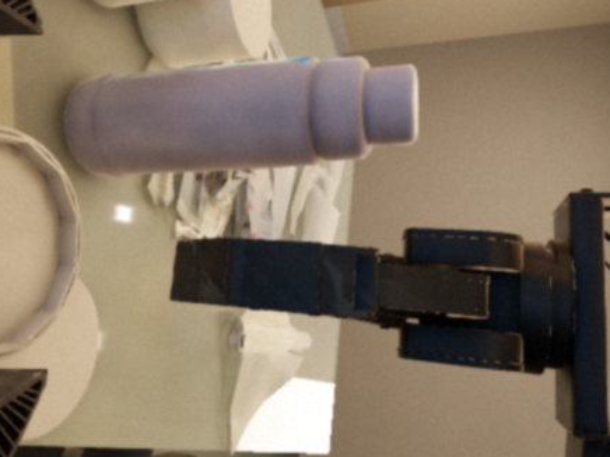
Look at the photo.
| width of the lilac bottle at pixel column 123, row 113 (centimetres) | 6.9 |
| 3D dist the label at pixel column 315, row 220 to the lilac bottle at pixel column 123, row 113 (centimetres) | 61.6 |
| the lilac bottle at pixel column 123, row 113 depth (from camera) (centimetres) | 33.9 |
